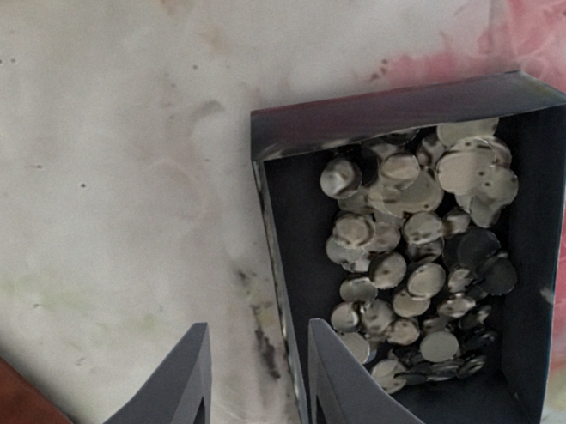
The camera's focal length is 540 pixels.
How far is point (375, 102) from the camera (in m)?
0.155
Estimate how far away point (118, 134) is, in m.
0.167
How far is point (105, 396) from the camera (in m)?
0.214
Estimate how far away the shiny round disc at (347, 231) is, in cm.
17.6
